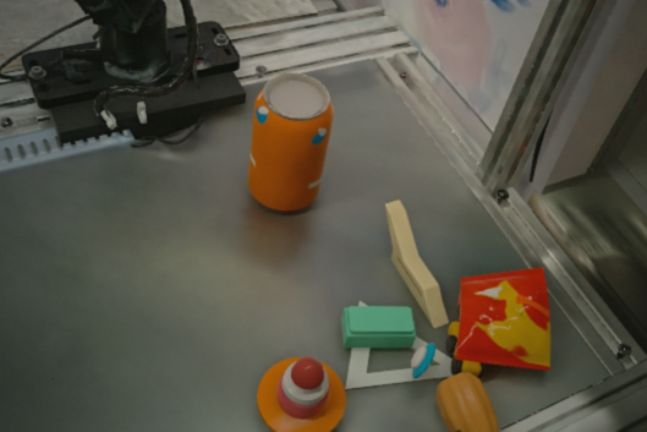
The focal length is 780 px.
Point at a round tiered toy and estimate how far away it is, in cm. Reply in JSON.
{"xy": [311, 406], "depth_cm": 55.2}
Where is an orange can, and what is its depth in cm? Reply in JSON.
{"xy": [286, 140], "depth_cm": 62.8}
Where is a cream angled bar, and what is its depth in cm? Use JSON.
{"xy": [411, 274], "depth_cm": 66.2}
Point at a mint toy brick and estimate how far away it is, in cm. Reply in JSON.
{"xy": [373, 320], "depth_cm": 61.6}
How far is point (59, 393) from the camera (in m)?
0.562
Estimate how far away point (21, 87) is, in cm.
75.4
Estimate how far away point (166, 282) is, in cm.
63.7
